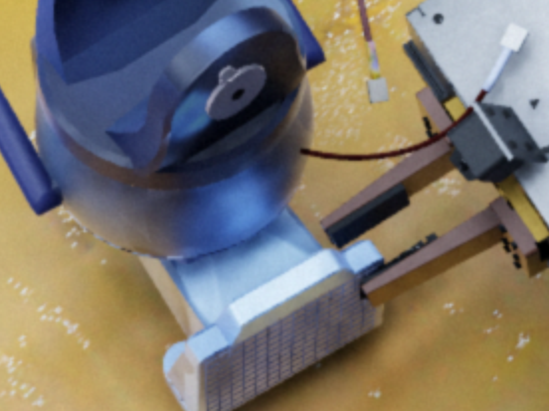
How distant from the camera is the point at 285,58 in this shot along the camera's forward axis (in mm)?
825

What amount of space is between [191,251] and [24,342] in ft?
0.363

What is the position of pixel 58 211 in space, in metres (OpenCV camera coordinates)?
(-0.096, 0.003, 0.982)

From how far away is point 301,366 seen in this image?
942 mm

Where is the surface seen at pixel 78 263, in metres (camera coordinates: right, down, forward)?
(-0.086, 0.025, 0.973)

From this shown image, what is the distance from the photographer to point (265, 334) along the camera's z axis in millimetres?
889

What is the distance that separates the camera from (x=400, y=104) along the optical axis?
1.016 meters

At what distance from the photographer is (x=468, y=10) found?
90.4cm

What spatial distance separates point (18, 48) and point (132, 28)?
0.163m

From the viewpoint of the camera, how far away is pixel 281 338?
902 mm

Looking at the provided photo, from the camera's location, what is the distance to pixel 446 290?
3.224 ft

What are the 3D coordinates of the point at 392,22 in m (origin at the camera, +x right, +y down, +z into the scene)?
(0.055, -0.085, 1.032)

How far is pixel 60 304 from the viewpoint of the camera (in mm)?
965

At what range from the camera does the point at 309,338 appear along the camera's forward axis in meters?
0.921
